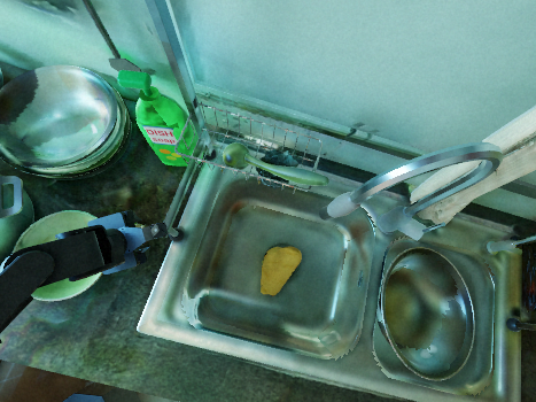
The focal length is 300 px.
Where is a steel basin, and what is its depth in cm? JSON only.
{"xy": [429, 331], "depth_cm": 80.7}
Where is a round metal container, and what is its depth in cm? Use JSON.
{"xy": [52, 125], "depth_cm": 66.4}
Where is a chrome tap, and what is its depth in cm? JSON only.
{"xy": [347, 202], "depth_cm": 44.1}
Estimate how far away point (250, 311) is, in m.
0.810
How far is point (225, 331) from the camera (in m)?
0.649
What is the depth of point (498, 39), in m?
0.381
